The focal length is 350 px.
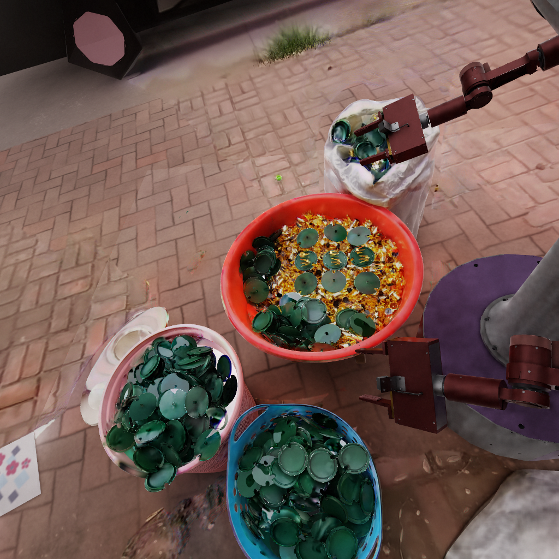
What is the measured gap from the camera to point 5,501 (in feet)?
4.247

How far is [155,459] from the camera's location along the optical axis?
87.4cm

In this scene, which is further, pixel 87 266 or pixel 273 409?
pixel 87 266

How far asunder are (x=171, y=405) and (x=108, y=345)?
0.710 m

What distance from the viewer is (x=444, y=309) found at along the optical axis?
105.1 centimetres

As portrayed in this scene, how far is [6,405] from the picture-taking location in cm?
152.8

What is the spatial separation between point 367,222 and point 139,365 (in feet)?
2.803

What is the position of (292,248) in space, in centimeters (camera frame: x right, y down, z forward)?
(4.5, -10.9, 121.9)

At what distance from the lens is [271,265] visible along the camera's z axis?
117.2 centimetres

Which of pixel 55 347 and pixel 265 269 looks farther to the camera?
pixel 55 347

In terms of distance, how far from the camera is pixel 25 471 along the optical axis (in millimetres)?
1343

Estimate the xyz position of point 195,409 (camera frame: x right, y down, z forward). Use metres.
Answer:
(-0.216, 0.332, 0.900)

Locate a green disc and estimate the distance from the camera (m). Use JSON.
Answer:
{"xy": [369, 281], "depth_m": 1.066}

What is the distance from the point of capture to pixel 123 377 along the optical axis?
3.529 ft

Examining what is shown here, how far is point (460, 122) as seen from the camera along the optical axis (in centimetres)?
198.7

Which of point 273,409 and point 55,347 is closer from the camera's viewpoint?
point 273,409

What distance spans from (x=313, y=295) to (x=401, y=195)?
41.8 cm

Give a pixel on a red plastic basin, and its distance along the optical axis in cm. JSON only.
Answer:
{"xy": [228, 285], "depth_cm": 109.5}

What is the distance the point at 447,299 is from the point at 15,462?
1705 mm
